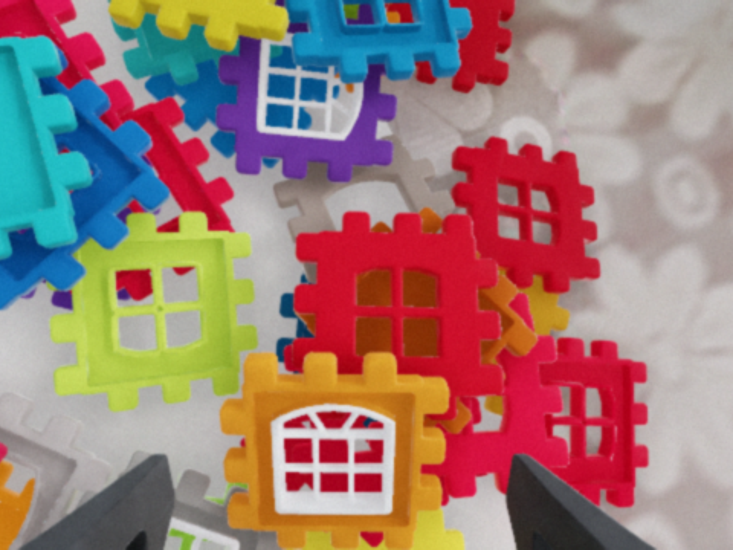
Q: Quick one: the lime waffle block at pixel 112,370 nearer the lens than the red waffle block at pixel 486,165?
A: Yep
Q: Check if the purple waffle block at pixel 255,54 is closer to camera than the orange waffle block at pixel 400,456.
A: Nope
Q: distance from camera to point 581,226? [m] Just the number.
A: 0.178
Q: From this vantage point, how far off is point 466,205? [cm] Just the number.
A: 17.0
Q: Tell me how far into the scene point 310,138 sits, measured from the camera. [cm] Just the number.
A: 14.8
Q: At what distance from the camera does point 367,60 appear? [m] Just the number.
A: 0.141
